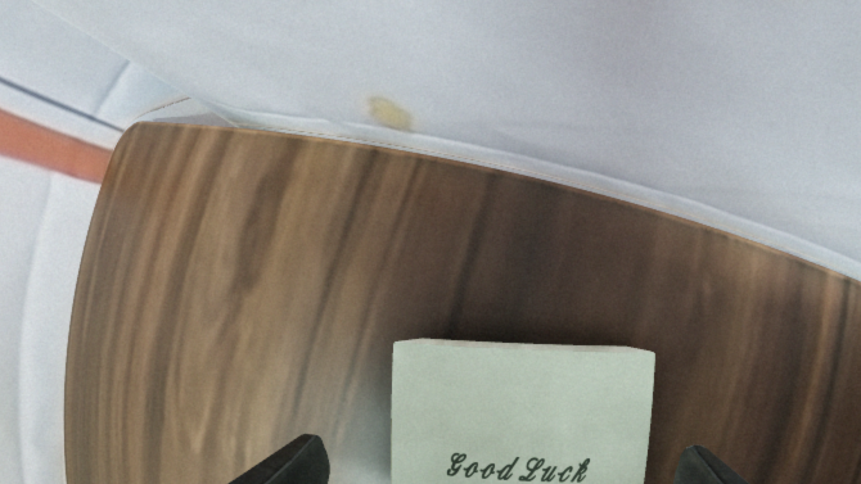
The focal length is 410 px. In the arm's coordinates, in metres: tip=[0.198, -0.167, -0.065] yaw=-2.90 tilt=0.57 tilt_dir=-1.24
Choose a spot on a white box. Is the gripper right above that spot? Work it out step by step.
White box: at (546, 474)
Going straight down, the gripper lands at: (506, 445)
Error right in the picture ≈ 0.012 m
Error up in the picture ≈ -0.008 m
Picture right, in the arm's axes = (cos(yaw), sin(yaw)) = (cos(-2.90), sin(-2.90)) = (-0.971, -0.239)
Picture up, in the arm's axes = (-sin(yaw), cos(yaw)) = (0.239, -0.971)
Move = error right * picture right + error up * picture up = 0.012 * (-0.971, -0.239) + (-0.008) * (0.239, -0.971) = (-0.014, 0.005) m
Target = tip + move = (0.198, -0.167) + (-0.014, 0.005) = (0.184, -0.162) m
Length of the move = sqrt((-0.014)^2 + 0.005^2) = 0.015 m
Lined up (within 0.02 m)? 0.015 < 0.02, so yes
